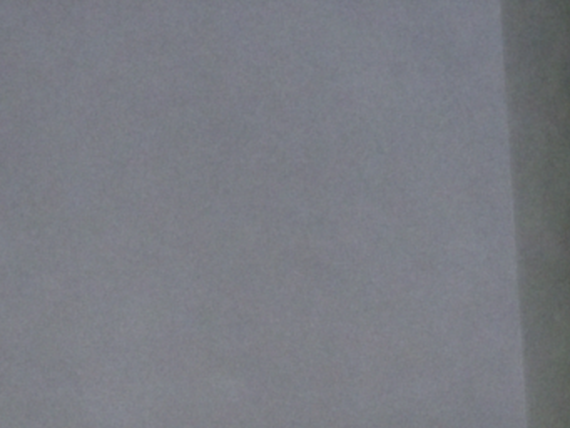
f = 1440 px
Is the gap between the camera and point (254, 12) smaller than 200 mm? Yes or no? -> No.
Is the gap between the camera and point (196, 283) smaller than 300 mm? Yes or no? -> No.
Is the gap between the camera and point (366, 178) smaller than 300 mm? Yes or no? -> No.
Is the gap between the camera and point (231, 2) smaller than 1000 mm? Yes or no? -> Yes.
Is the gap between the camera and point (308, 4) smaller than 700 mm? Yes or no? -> Yes.
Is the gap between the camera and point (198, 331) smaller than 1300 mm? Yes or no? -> Yes.
